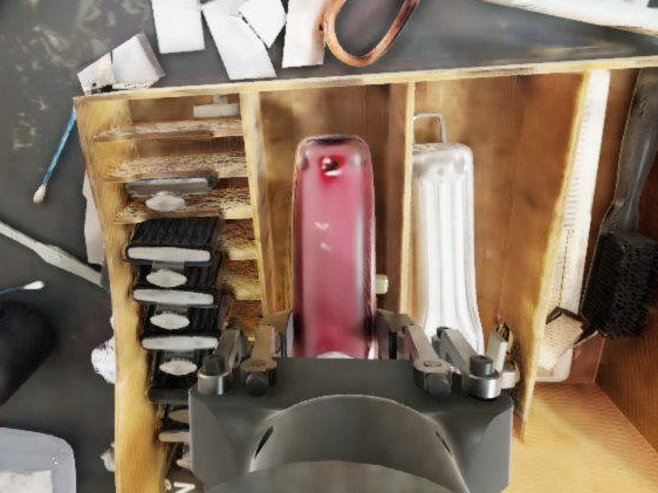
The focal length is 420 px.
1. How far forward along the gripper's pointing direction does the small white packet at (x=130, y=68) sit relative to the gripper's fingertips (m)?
0.016 metres
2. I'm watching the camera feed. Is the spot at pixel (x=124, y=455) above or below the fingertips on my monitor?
Below
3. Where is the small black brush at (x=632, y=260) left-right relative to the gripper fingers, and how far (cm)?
17.4 centimetres right
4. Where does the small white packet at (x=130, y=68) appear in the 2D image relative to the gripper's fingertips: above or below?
Above
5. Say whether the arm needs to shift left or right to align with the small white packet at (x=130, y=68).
Left
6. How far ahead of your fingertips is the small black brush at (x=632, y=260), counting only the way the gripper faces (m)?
0.020 metres
